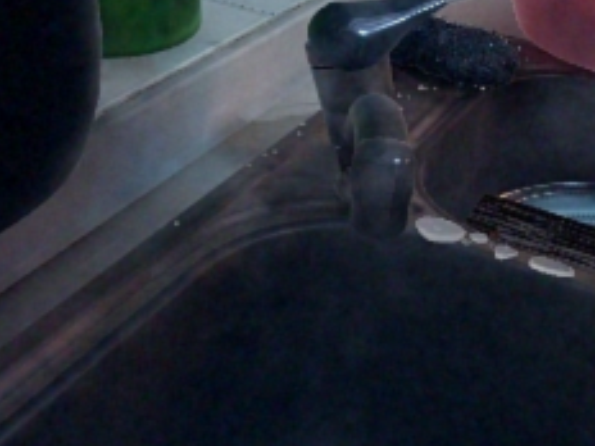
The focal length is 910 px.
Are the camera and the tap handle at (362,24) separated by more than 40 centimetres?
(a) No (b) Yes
b
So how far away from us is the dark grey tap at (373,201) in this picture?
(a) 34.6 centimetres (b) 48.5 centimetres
a
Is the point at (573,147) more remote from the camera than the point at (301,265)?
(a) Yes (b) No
a
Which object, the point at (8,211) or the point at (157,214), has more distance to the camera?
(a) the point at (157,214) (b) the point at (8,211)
a
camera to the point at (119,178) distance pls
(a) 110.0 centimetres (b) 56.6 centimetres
b
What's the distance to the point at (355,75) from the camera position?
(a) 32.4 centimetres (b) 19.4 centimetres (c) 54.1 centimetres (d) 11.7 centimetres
c
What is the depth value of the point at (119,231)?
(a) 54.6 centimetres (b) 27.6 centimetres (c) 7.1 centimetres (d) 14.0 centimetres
a
